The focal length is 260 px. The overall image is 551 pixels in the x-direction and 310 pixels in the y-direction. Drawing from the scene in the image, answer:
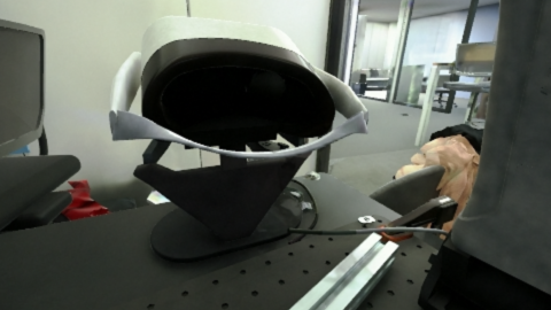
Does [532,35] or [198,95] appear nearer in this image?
[532,35]

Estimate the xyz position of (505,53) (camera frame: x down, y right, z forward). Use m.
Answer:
(-0.039, 0.088, 0.101)

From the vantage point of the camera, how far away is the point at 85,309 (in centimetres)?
20.4

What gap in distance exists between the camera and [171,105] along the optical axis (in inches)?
9.44

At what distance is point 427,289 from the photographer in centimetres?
19.5

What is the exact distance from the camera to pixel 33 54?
69.1 centimetres

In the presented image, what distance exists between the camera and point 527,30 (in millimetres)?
93

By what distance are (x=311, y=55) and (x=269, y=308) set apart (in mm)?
1920

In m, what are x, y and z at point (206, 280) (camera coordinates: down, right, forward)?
(0.108, -0.061, 0.220)

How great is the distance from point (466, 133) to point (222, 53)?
1.504 feet

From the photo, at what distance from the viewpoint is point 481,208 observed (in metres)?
0.14

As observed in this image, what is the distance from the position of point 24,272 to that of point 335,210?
34.1 centimetres

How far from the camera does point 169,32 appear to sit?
0.22m

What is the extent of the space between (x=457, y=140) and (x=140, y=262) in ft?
1.73

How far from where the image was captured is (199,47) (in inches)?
8.18

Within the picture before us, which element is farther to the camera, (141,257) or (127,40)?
(127,40)

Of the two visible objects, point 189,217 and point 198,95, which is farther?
point 189,217
